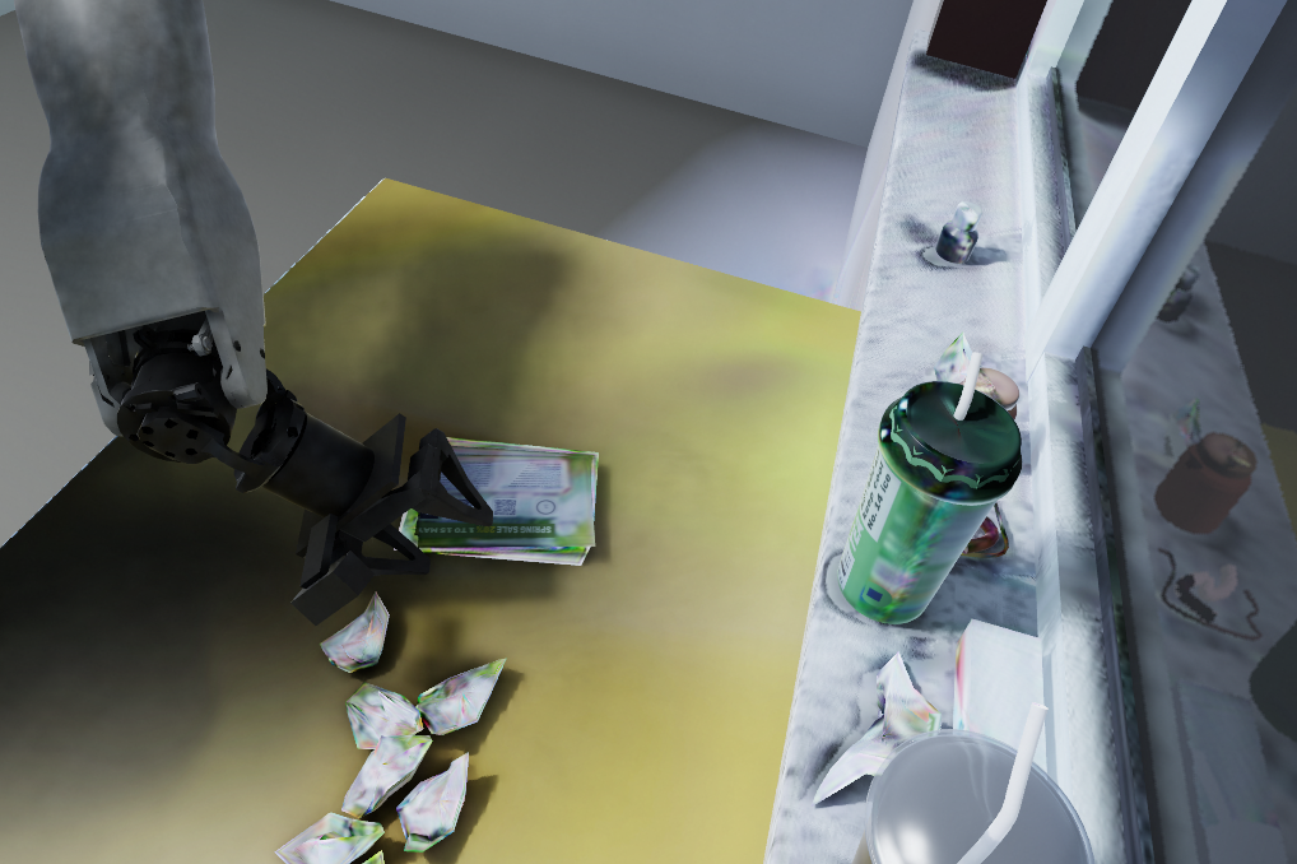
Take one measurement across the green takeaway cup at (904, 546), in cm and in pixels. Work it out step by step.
True size ≈ 6.2 cm
Endpoints: (853, 522), (951, 568)
Size in pixels = √((951 − 853)² + (568 − 522)²) = 108 px
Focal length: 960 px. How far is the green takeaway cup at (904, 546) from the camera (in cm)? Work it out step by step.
Distance from the camera = focal length × true size / size in pixels = 960 × 6.2 / 108 = 55.1 cm
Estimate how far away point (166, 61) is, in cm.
59.2
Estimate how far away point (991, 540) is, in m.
0.639
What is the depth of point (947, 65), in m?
1.291
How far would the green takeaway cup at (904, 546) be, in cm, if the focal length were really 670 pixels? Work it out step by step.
Distance from the camera = focal length × true size / size in pixels = 670 × 6.2 / 108 = 38.5 cm
